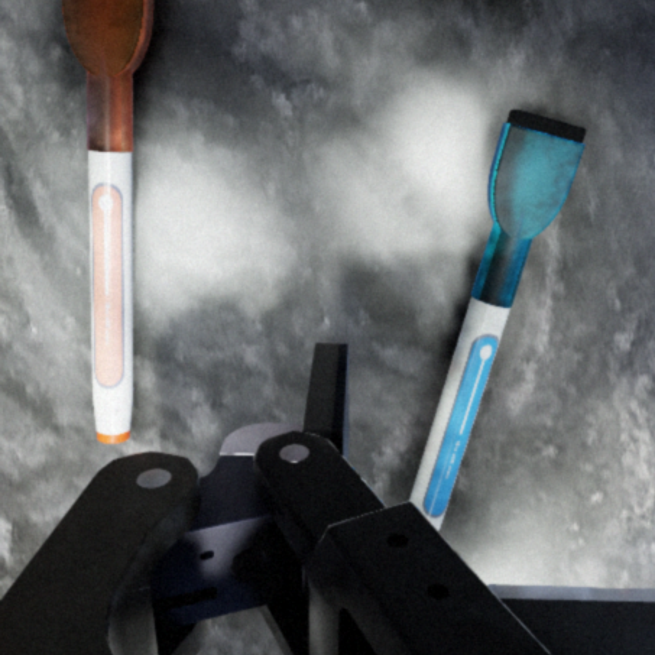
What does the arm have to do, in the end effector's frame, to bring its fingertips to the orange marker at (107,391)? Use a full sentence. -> It's 93 millimeters left, 21 millimeters down and 34 millimeters forward in the gripper's frame.
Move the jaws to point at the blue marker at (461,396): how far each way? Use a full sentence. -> Along its own axes, the gripper should go toward the blue marker at (461,396) by 5 millimeters left and 22 millimeters down.
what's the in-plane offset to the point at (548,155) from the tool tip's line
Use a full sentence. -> Pointing the fingers straight at the point at (548,155) calls for a shift of 13 millimeters right and 36 millimeters up.
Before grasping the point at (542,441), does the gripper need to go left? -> No
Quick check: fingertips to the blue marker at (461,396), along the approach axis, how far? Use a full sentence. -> For the fingertips to be even with the blue marker at (461,396), the arm must advance 34 millimeters.
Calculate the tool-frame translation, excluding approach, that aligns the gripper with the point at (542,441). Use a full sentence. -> It's 18 millimeters right and 40 millimeters down in the gripper's frame.
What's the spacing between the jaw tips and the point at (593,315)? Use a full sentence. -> The gap from the gripper tips to the point at (593,315) is around 57 millimeters.
